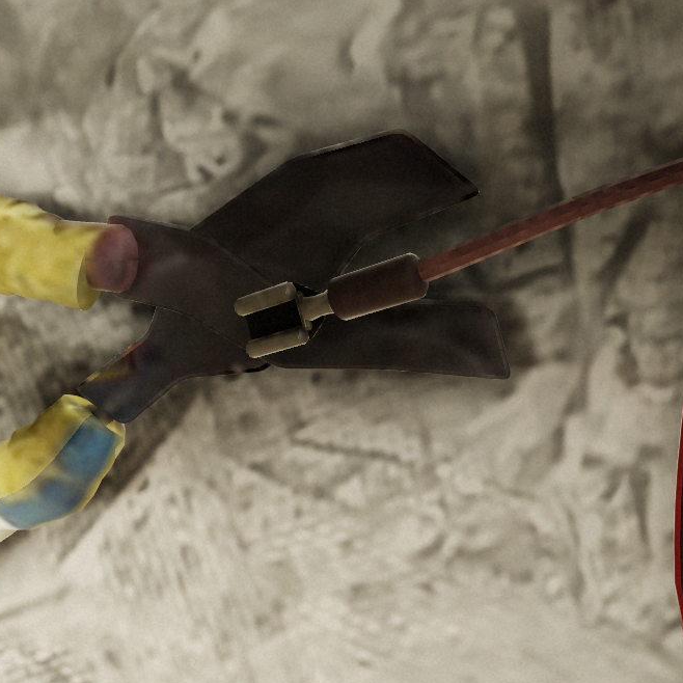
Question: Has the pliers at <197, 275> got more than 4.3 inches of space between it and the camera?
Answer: yes

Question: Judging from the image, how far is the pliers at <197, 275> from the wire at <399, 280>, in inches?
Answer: About 3.1 inches.

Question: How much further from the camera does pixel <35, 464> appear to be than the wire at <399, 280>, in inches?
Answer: Roughly 2.7 inches.

